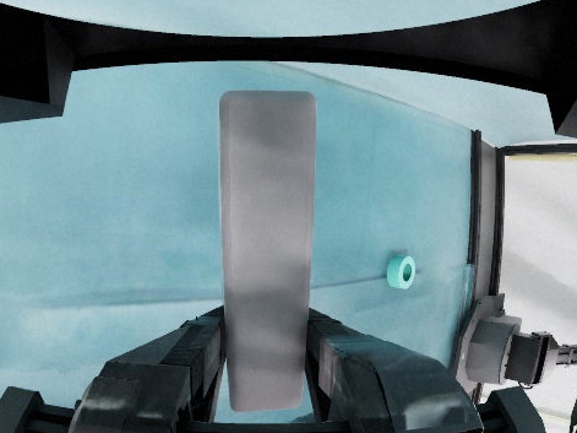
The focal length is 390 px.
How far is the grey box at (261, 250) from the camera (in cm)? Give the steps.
True size ≈ 3.2 cm
Edges: (220, 250), (312, 250)
Size in the image = 312 − 220 = 92 px
Depth = focal length × true size ÷ size in the image = 390 × 3.2 ÷ 92 = 13.6 cm
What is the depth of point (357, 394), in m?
0.087
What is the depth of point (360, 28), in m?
0.309
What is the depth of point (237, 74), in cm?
32.8
